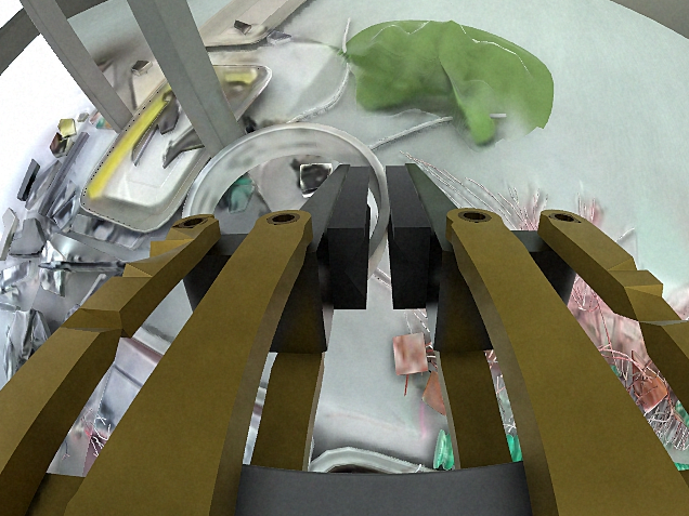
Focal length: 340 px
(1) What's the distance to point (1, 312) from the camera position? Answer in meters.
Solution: 0.320
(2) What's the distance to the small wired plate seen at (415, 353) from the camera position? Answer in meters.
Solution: 0.231
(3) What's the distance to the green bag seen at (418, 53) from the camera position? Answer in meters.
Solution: 0.328
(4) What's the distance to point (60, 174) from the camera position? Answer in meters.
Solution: 0.389
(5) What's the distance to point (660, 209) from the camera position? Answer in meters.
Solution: 0.251
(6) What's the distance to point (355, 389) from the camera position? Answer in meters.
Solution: 0.235
